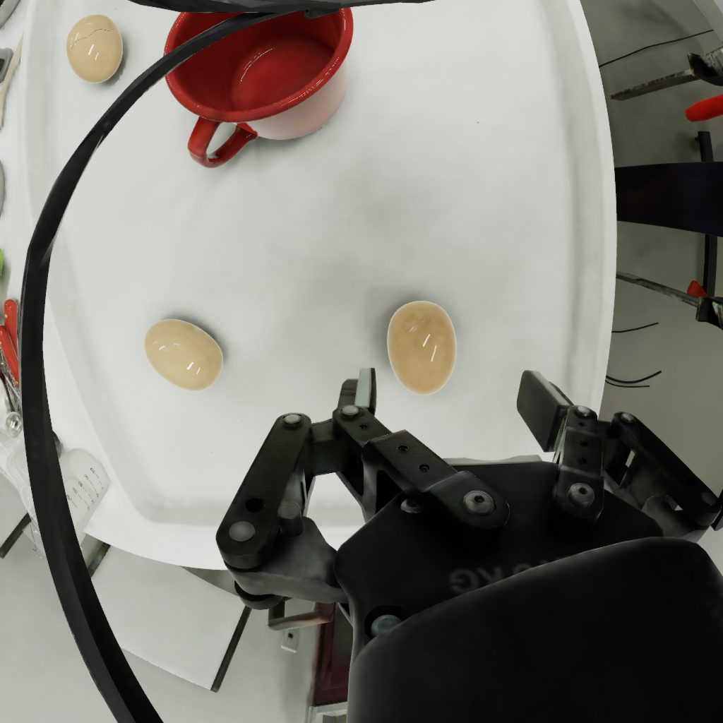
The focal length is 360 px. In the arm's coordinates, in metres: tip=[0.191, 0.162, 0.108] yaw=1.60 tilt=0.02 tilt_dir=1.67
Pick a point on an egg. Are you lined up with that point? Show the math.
Egg: at (428, 346)
Spot straight below the gripper: (433, 349)
Gap right in the picture ≈ -0.003 m
Gap up in the picture ≈ 0.002 m
Picture right, in the arm's axes = (cos(yaw), sin(yaw)) = (cos(1.60), sin(1.60)) = (-0.029, 1.000)
Picture up, in the arm's axes = (-sin(yaw), cos(yaw)) = (-1.000, -0.029)
Move = gap right × picture right + gap up × picture up = -0.003 × (-0.029, 1.000) + 0.002 × (-1.000, -0.029) = (-0.002, -0.003) m
New position = tip + move = (0.191, 0.162) + (-0.002, -0.003) = (0.189, 0.159) m
Distance to move = √((-0.002)² + (-0.003)²) = 0.004 m
Lined up (within 0.02 m)? 0.004 < 0.02, so yes
